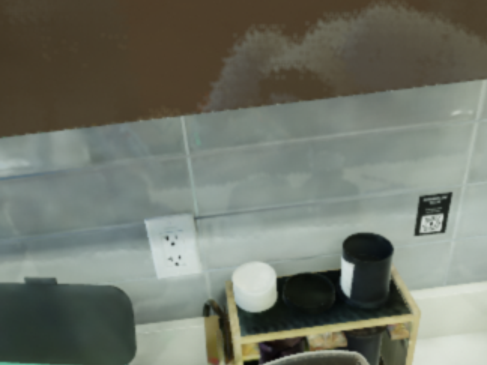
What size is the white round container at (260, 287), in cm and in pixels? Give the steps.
Physical size ≈ 7.5 cm
Edge pixels: (254, 261), (254, 312)
Size in the image = 312 - 261 = 51 px
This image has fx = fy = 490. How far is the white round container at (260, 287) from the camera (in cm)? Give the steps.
Distance = focal length · physical size / size in the image = 490 · 7.5 / 51 = 72.1 cm
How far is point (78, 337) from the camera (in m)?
0.635
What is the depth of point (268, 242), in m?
0.768
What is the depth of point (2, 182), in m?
0.676
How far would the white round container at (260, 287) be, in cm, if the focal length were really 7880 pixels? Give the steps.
Distance = focal length · physical size / size in the image = 7880 · 7.5 / 51 = 1158.8 cm
